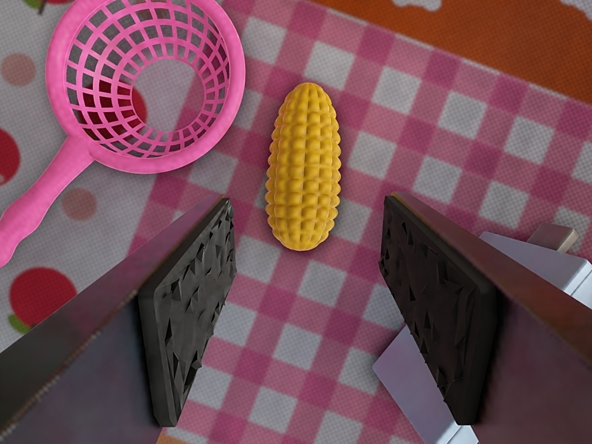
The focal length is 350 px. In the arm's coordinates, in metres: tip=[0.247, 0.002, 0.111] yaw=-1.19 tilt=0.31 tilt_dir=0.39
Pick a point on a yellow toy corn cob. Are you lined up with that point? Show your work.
Yellow toy corn cob: pixel (300, 213)
Spot straight below the gripper: (306, 232)
Offset right in the image ≈ -0.002 m
Offset up in the image ≈ 0.006 m
Image right, in the arm's axes = (cos(yaw), sin(yaw)) = (cos(-1.19), sin(-1.19)) = (0.372, -0.928)
Image up, in the arm's axes = (-sin(yaw), cos(yaw)) = (0.928, 0.372)
Move = offset right × image right + offset up × image up = -0.002 × (0.372, -0.928) + 0.006 × (0.928, 0.372) = (0.005, 0.004) m
Goal = tip + move = (0.247, 0.002) + (0.005, 0.004) = (0.252, 0.006) m
Length of the move = √(0.005² + 0.004²) = 0.006 m
Lined up (within 0.02 m)? 0.006 < 0.02, so yes
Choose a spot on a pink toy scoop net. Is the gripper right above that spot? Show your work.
Pink toy scoop net: pixel (33, 206)
Spot straight below the gripper: (306, 232)
Offset right in the image ≈ -0.096 m
Offset up in the image ≈ 0.010 m
Image right, in the arm's axes = (cos(yaw), sin(yaw)) = (cos(-1.19), sin(-1.19)) = (0.372, -0.928)
Image up, in the arm's axes = (-sin(yaw), cos(yaw)) = (0.928, 0.372)
Move = offset right × image right + offset up × image up = -0.096 × (0.372, -0.928) + 0.010 × (0.928, 0.372) = (-0.026, 0.093) m
Goal = tip + move = (0.247, 0.002) + (-0.026, 0.093) = (0.221, 0.095) m
Length of the move = √((-0.026)² + 0.093²) = 0.097 m
Lined up (within 0.02 m)? 0.097 ≥ 0.02, so no
